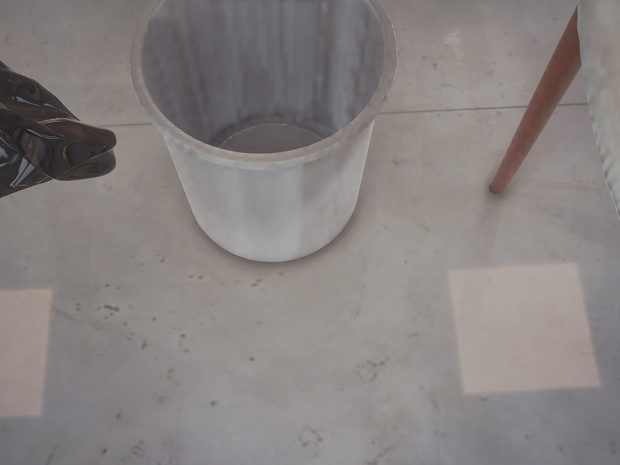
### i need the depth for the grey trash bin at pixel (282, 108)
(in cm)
101 cm.

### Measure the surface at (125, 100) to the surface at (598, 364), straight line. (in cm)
59 cm.

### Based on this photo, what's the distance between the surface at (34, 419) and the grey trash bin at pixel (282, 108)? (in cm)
42 cm.

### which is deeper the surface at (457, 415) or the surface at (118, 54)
The surface at (118, 54).

